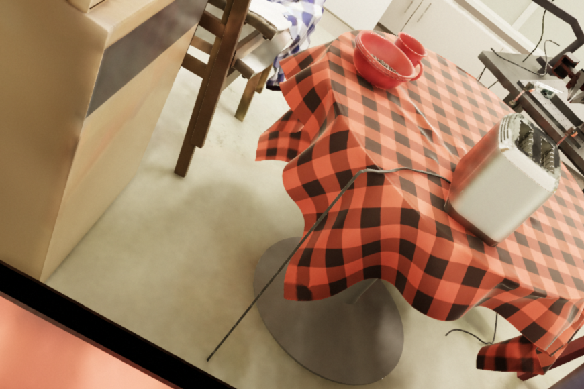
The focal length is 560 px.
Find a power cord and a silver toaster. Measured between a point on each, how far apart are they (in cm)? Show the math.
Power cord: pixel (333, 202), depth ≈ 111.5 cm
Silver toaster: pixel (510, 155), depth ≈ 105.6 cm
Difference in the image plane ≈ 34.2 cm
Depth difference = 111.5 − 105.6 = 5.9 cm
Distance = √(difference in the image plane² + depth difference²) = √(34.2² + 5.9²) = 34.7 cm
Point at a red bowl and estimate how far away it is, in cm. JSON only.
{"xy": [366, 66], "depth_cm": 128.9}
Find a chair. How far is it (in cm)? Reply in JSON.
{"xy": [243, 7], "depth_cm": 148.7}
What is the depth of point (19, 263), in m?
1.31
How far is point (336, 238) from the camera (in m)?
1.17
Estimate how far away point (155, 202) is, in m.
1.76
